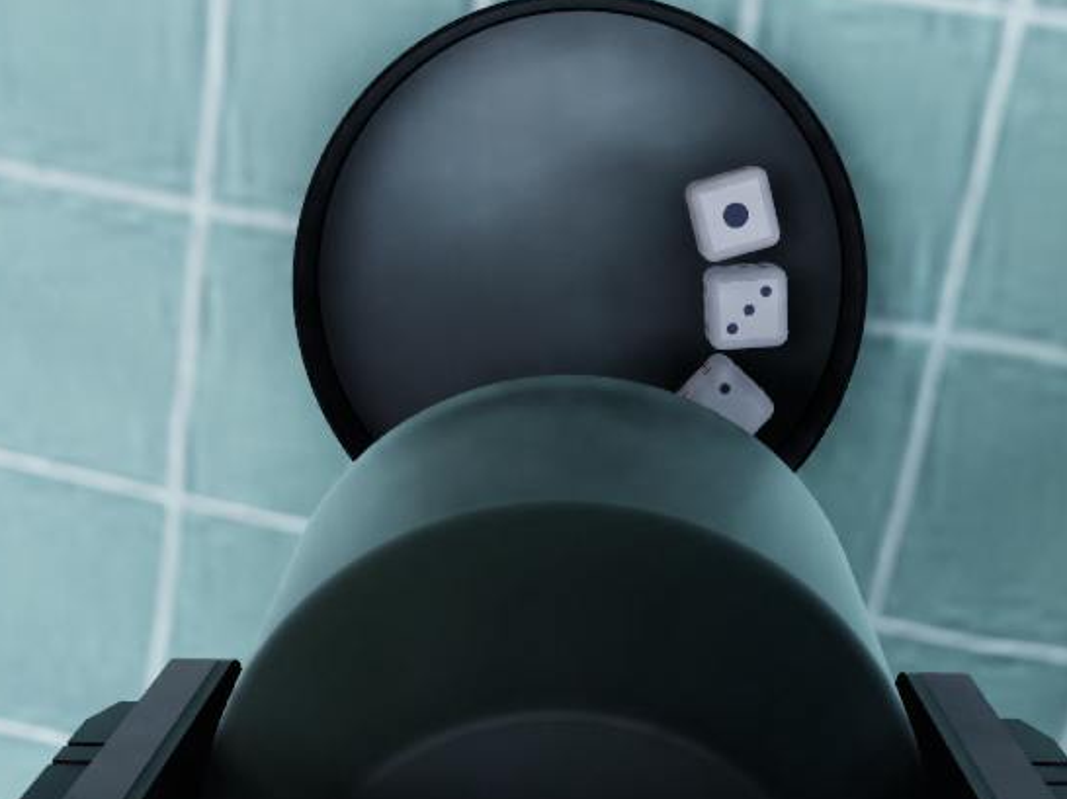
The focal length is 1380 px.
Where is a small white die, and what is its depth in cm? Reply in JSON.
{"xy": [755, 309], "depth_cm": 20.1}
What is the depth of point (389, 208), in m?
0.210
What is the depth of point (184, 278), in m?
0.217
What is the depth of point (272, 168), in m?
0.212
